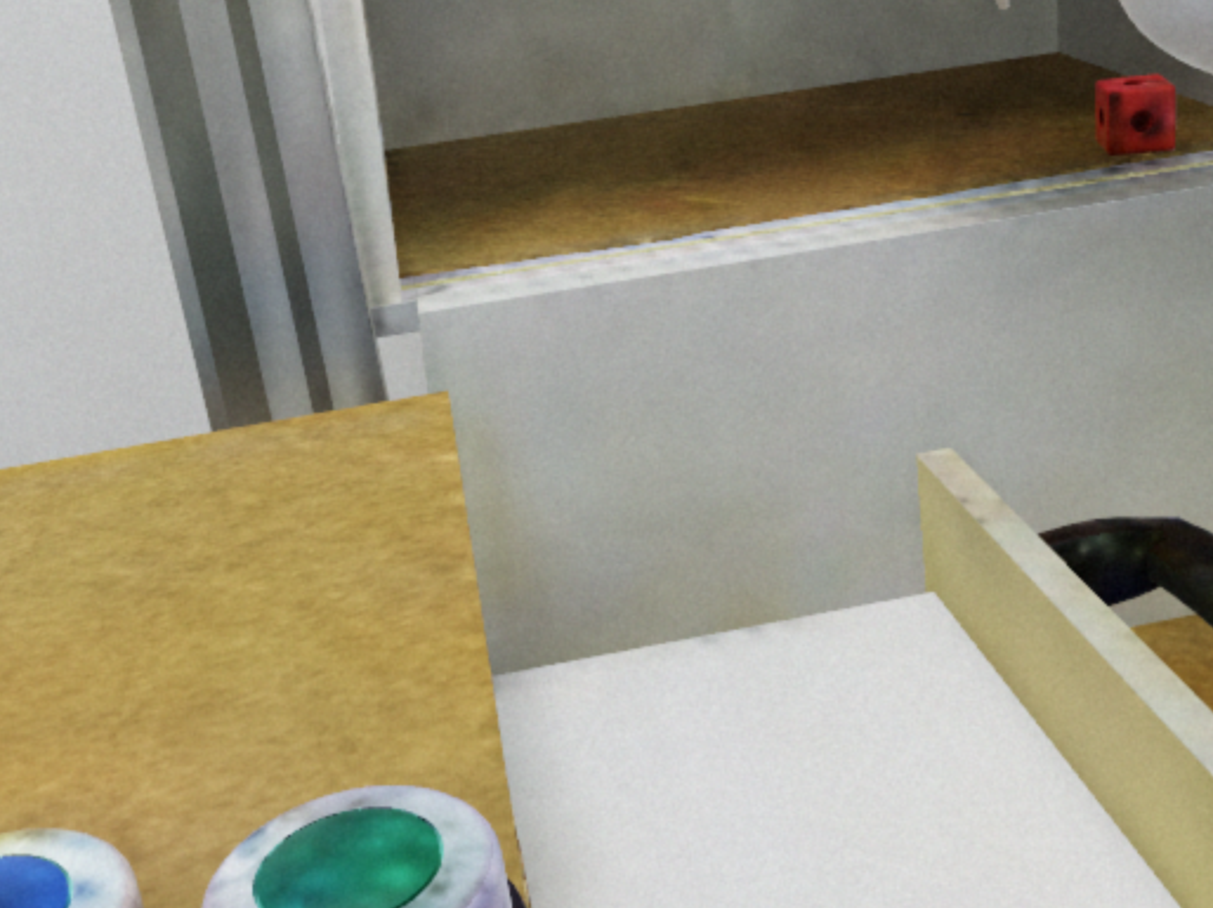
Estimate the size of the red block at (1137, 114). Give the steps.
Real size: about 4.2 cm
Edge pixels: (1095, 114), (1174, 114)
Size in pixels = 1174 - 1095 = 79 px
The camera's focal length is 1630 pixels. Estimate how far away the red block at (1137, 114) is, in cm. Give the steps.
Depth = focal length * real size / size in pixels = 1630 * 4.2 / 79 = 86.7 cm
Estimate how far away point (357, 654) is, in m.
0.511
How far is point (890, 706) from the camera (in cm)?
64.9
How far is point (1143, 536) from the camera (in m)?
0.658
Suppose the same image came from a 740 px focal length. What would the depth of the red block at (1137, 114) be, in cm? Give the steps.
Depth = focal length * real size / size in pixels = 740 * 4.2 / 79 = 39.3 cm
